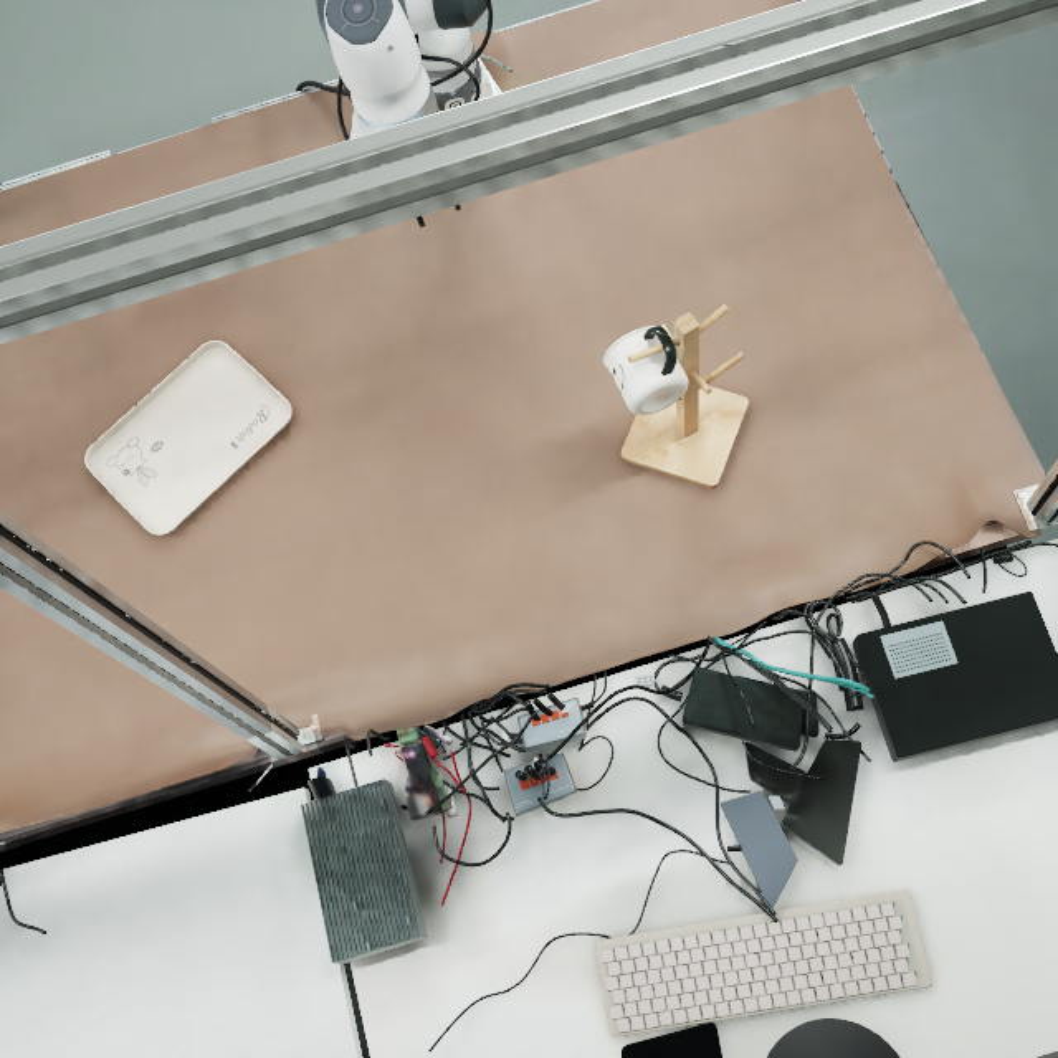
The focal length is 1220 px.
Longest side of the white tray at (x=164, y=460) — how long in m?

0.31 metres

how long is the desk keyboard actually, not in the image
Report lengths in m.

0.43 metres

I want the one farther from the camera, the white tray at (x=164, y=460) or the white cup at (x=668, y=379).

The white tray

